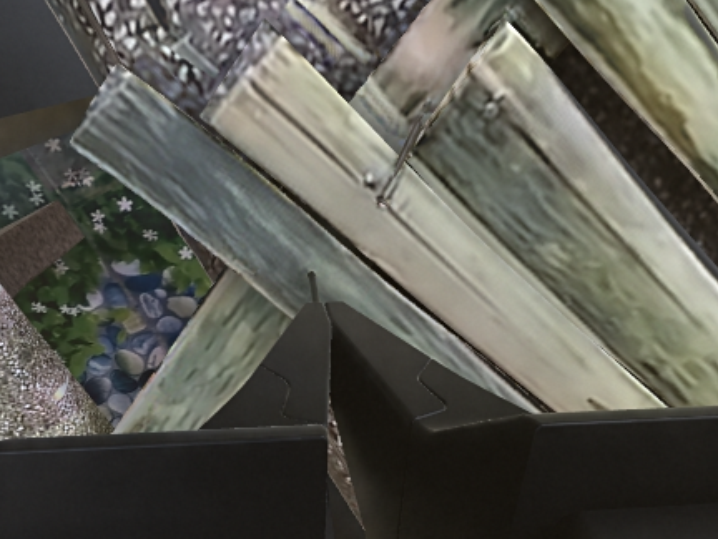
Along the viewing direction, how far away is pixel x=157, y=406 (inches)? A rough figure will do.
approximately 6 in
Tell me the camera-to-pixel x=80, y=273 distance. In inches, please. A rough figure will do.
approximately 29 in
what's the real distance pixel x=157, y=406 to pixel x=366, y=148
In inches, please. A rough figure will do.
approximately 4 in
